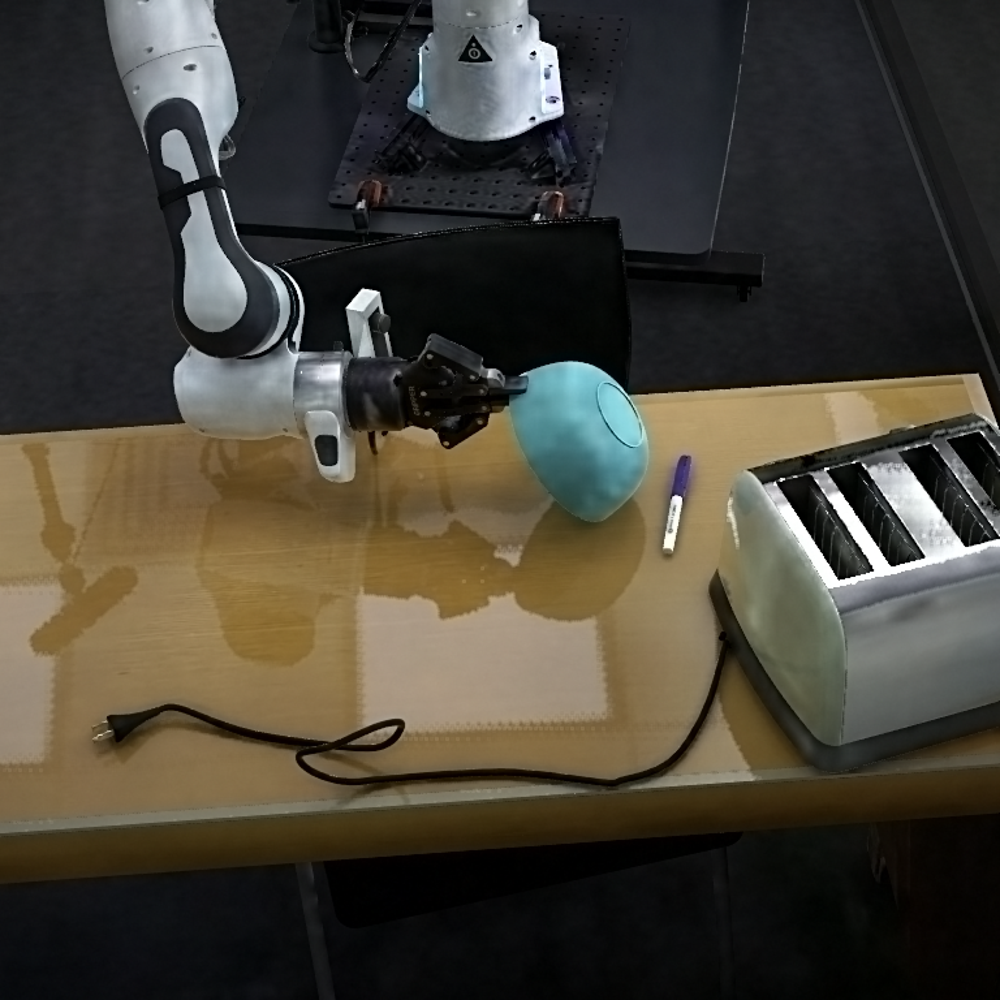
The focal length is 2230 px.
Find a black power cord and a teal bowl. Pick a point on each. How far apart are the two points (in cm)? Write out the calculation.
Black power cord: pixel (121, 723), depth ≈ 204.4 cm
Teal bowl: pixel (597, 448), depth ≈ 216.8 cm
Offset in the image plane ≈ 51.0 cm
Depth offset = 216.8 − 204.4 = 12.4 cm
Straight-line distance = √(offset in the image plane² + depth offset²) = √(51.0² + 12.4²) = 52.5 cm
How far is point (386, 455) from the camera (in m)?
2.344
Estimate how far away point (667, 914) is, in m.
2.885
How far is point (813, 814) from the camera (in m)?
2.049
